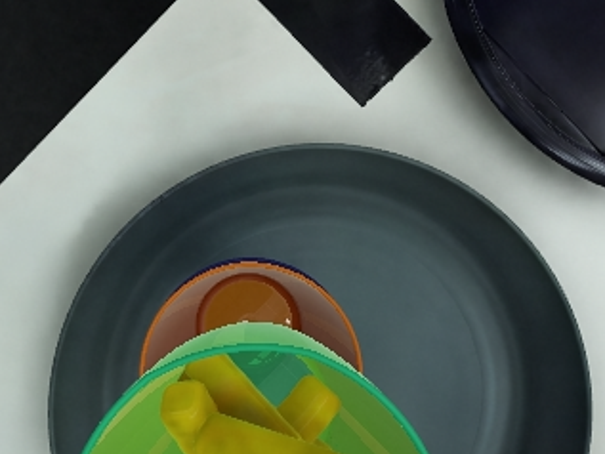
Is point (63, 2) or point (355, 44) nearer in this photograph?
point (355, 44)

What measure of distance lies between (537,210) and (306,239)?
0.397 feet

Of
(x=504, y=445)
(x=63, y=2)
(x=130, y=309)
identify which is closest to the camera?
(x=130, y=309)

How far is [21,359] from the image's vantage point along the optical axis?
12.23 inches

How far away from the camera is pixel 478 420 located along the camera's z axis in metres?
0.33

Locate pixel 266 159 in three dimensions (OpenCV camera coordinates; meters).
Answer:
(-0.017, -0.032, 0.285)

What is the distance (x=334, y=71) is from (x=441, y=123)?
6.1 cm

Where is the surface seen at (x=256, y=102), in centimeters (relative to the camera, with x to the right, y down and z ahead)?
(-2.4, -6.4, 31.4)

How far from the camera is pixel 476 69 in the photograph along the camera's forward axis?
29.4 centimetres

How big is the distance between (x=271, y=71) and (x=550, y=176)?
0.504 feet

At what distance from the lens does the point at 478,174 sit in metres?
0.33

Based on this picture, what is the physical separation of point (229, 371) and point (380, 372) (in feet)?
0.56

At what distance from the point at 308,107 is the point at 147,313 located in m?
0.13

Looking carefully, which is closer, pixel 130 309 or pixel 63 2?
pixel 130 309

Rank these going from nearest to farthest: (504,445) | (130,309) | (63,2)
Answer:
(130,309) → (504,445) → (63,2)

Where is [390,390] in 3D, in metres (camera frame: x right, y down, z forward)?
(0.044, 0.083, 0.325)

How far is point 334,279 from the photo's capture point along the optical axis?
31.8cm

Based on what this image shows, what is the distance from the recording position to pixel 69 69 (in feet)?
3.43

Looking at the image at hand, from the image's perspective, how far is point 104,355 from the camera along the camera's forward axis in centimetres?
30.6

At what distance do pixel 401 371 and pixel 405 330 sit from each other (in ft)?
0.07

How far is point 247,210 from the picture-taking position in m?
0.31

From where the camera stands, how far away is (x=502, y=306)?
0.33m
